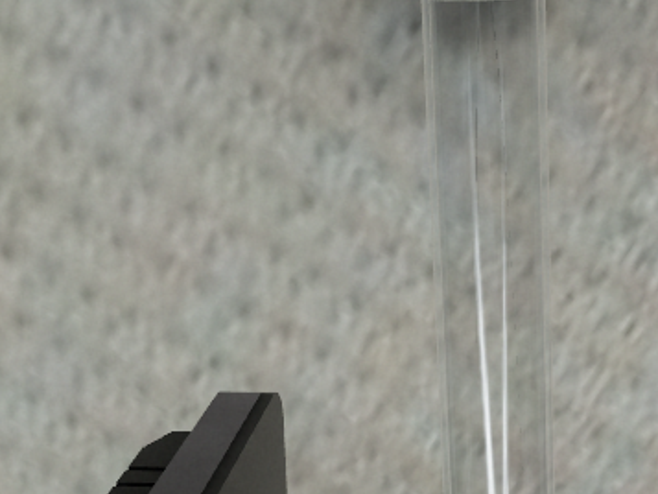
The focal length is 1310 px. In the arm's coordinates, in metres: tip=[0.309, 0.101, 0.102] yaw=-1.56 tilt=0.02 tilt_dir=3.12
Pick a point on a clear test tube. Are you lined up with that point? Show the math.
Clear test tube: at (476, 69)
Going straight down, the gripper lands at: (489, 335)
Offset right in the image: about -0.003 m
Offset up in the image: about 0.041 m
Image right, in the arm's axes = (cos(yaw), sin(yaw)) = (cos(-1.56), sin(-1.56)) = (0.011, -1.000)
Image up, in the arm's axes = (-sin(yaw), cos(yaw)) = (1.000, 0.011)
Move = offset right * image right + offset up * image up = -0.003 * (0.011, -1.000) + 0.041 * (1.000, 0.011) = (0.041, 0.003) m
New position = tip + move = (0.309, 0.101) + (0.041, 0.003) = (0.350, 0.104) m
Distance to move = sqrt(0.041^2 + 0.003^2) = 0.041 m
Lined up (within 0.02 m)? 0.041 >= 0.02, so no
